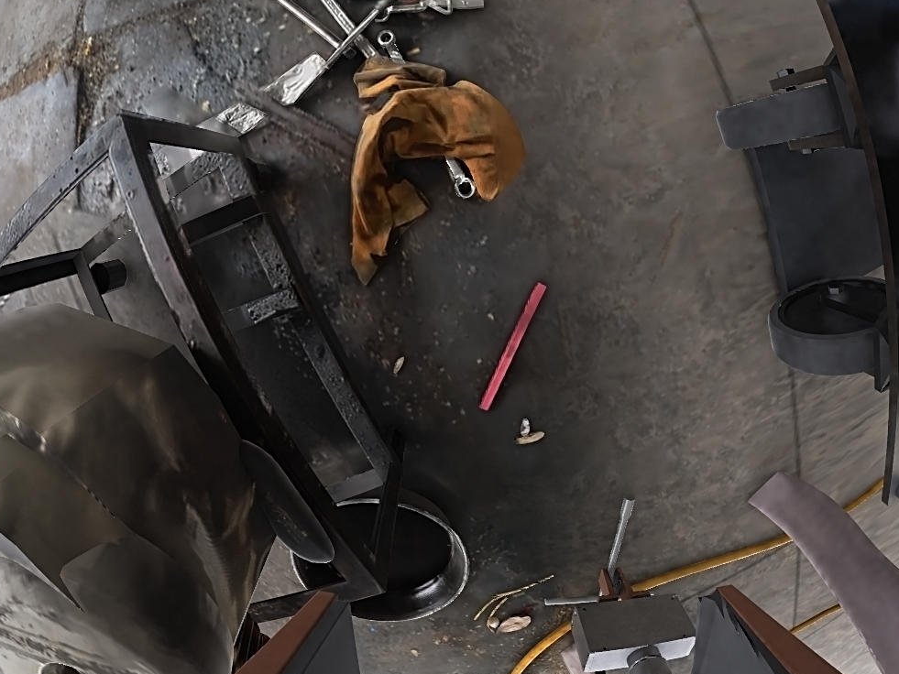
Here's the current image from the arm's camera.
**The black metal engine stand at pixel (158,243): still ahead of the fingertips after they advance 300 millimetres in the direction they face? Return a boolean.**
False

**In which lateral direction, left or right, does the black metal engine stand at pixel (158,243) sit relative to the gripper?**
Left.

